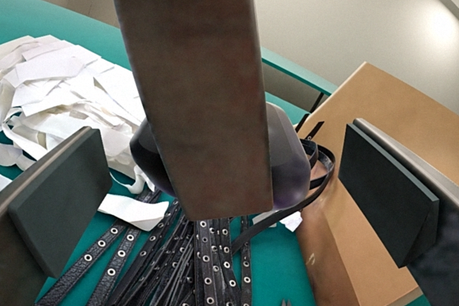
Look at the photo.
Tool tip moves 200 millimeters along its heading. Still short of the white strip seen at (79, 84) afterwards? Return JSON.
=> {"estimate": true}
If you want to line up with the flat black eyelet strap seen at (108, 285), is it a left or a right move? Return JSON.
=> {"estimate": "left"}
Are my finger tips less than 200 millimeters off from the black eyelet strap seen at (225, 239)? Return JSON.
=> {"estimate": false}
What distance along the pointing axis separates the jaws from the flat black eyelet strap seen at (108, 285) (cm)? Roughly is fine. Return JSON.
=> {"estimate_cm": 9}
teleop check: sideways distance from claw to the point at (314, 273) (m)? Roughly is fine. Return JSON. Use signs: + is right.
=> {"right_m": 0.15}
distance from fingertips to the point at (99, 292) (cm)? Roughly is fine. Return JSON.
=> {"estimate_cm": 28}
